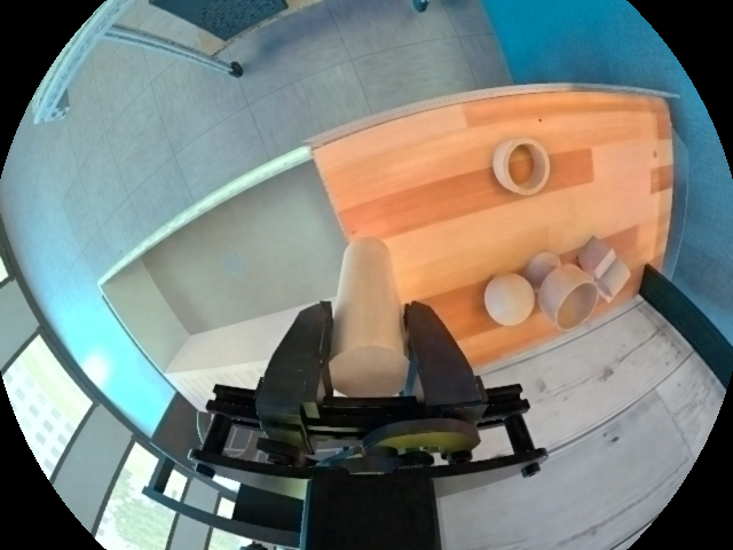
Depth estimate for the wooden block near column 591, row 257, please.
Approx. 17 centimeters.

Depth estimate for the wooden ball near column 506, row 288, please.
Approx. 17 centimeters.

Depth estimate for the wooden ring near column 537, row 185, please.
Approx. 15 centimeters.

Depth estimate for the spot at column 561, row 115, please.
Approx. 13 centimeters.

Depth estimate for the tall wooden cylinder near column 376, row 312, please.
Approx. 9 centimeters.

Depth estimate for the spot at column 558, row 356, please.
Approx. 22 centimeters.

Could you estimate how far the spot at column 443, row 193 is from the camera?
Approx. 17 centimeters.

